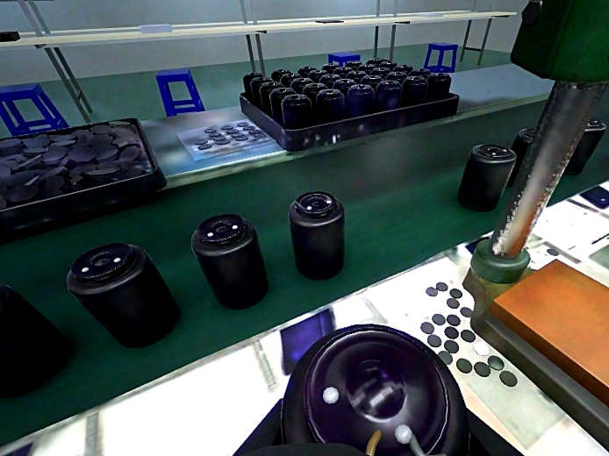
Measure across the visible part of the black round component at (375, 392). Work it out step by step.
Physical span ~ 4.5 cm
Edge pixels: (307, 374), (450, 412)
Span in pixels = sqrt((450 - 307)**2 + (412 - 374)**2) = 148 px
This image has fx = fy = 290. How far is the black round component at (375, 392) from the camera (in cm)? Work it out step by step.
Depth = focal length * physical span / span in pixels = 290 * 4.5 / 148 = 8.8 cm
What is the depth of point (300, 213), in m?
0.320
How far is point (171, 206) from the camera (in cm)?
48.5
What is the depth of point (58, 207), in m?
0.418
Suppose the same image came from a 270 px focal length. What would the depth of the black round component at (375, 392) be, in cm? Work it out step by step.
Depth = focal length * physical span / span in pixels = 270 * 4.5 / 148 = 8.2 cm
